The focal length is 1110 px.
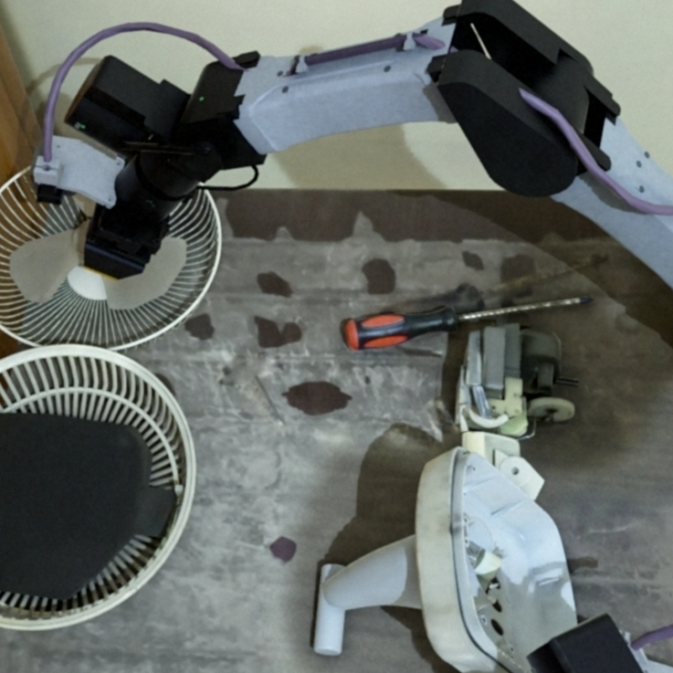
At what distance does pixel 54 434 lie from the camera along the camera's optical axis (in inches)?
38.20

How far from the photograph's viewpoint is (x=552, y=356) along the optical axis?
977 millimetres

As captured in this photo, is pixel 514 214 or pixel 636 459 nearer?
pixel 636 459

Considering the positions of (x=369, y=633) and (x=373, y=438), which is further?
(x=373, y=438)

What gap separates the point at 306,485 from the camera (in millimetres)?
969

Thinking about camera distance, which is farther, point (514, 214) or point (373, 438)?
point (514, 214)

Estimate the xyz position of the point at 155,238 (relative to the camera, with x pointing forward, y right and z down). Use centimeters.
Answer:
(98.6, -16.2, -8.8)

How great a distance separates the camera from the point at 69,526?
92.8 centimetres

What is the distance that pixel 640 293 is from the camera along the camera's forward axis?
1054 mm

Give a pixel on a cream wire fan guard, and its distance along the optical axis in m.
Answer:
[90,282], 1.069 m

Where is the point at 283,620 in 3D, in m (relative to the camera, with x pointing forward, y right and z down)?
(0.912, -0.043, 0.232)

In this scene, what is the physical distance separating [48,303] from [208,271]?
0.519ft

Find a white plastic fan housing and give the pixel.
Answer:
(504,532)

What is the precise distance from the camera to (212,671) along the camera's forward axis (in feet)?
2.930

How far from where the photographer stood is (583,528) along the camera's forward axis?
0.944 metres

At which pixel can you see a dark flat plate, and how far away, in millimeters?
(62, 478), 949 millimeters

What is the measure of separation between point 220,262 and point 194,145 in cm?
25.2

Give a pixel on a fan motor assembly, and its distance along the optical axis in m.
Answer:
(513, 357), 0.962 m

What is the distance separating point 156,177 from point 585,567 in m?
0.482

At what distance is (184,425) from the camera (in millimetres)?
927

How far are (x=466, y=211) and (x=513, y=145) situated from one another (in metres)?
0.353

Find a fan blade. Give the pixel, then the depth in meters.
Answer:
(37, 259), 1.062 meters
